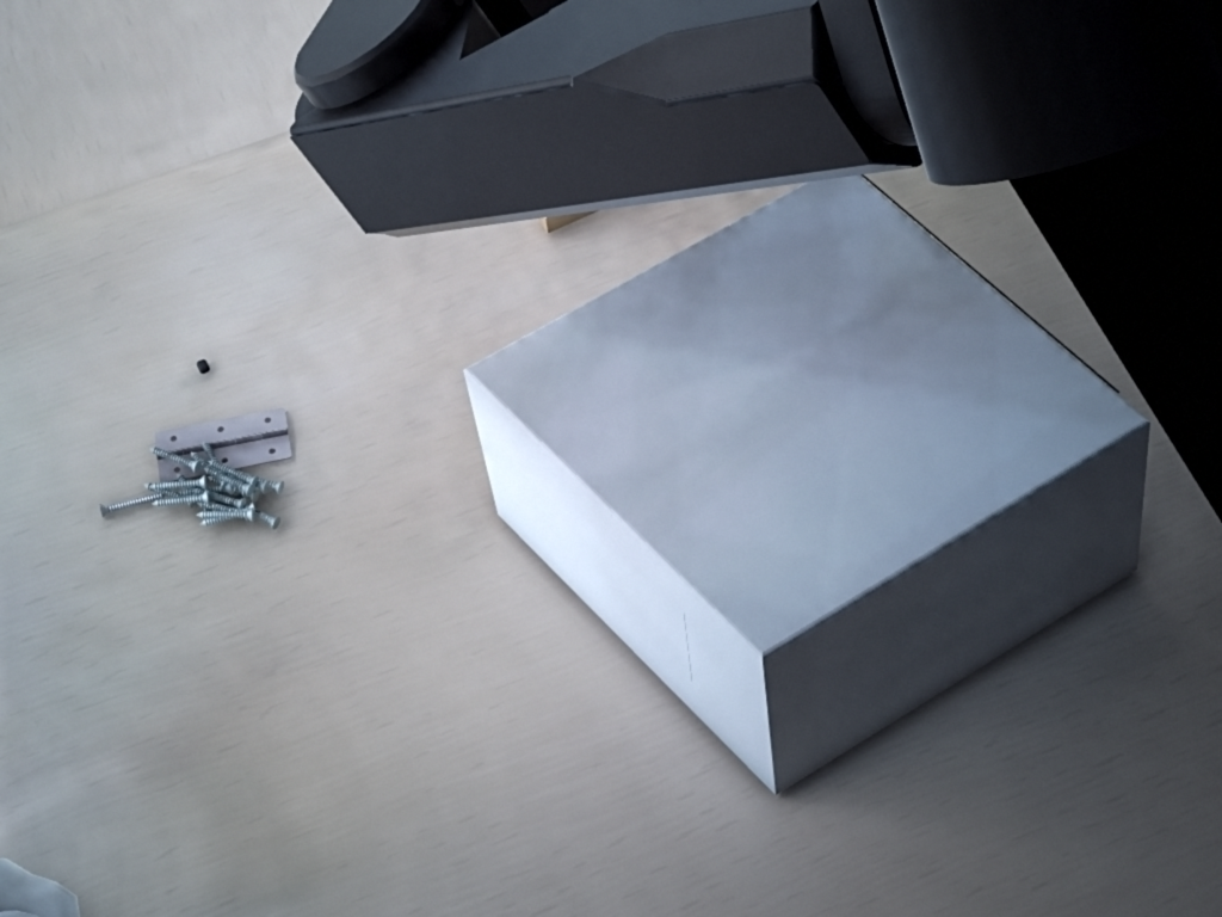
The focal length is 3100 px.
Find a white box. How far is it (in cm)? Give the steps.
Location: (807, 379)
Edge pixels: (586, 603), (1036, 322)
Size in pixels = sqrt((1036 - 586)**2 + (603 - 322)**2) = 531 px
Real size ~ 26.5 cm
Distance = focal length * real size / size in pixels = 3100 * 26.5 / 531 = 154.7 cm
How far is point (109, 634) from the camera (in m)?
1.601
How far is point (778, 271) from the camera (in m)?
1.534
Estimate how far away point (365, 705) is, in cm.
156.3
